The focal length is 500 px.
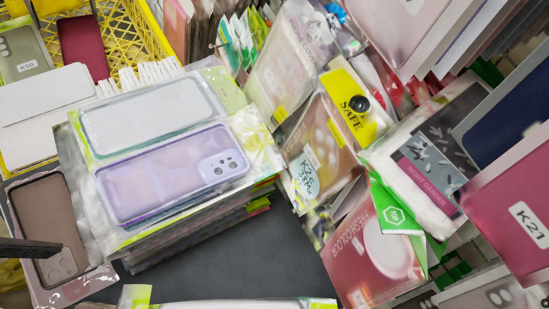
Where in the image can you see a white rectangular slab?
(38, 103)

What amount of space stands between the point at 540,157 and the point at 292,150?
33.7 centimetres

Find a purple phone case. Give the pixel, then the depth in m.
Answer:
[164, 176], 0.594 m

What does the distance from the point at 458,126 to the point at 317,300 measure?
0.275 m

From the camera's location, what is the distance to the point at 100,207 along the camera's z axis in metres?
0.576

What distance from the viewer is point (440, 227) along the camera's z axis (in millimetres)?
420

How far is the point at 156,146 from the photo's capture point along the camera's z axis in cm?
60.5

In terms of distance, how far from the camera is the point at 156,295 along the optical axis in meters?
0.673

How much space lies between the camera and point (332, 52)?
0.529m

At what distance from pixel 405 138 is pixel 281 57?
0.674 feet

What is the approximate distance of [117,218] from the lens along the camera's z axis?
0.561m

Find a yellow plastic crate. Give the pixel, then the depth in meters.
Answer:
[165, 46], 0.883 meters

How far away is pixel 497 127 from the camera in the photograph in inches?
13.97

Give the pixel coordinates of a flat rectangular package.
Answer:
[157, 105]

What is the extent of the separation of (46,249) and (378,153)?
0.293m

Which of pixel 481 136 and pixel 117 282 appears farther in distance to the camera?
pixel 117 282

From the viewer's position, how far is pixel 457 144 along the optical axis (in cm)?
46.0

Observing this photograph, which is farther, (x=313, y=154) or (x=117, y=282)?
(x=117, y=282)

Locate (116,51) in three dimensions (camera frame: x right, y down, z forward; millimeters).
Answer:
(-318, -206, 1004)

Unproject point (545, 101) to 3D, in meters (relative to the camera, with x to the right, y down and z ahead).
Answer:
(0.171, -0.033, 0.315)

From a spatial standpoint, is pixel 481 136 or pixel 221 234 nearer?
pixel 481 136
